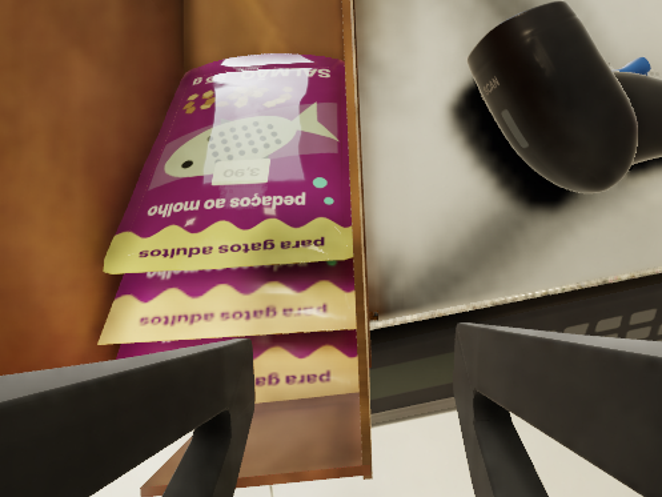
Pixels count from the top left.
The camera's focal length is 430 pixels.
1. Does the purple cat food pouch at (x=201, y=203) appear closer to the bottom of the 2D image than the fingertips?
no
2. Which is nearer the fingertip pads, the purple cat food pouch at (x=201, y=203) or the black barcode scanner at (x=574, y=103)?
purple cat food pouch
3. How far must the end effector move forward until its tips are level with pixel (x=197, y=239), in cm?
8.5
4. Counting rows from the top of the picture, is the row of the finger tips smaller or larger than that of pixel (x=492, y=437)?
smaller
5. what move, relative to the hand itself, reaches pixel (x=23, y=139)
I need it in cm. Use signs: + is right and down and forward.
(-10.1, -4.3, 5.7)
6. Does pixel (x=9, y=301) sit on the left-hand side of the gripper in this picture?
yes
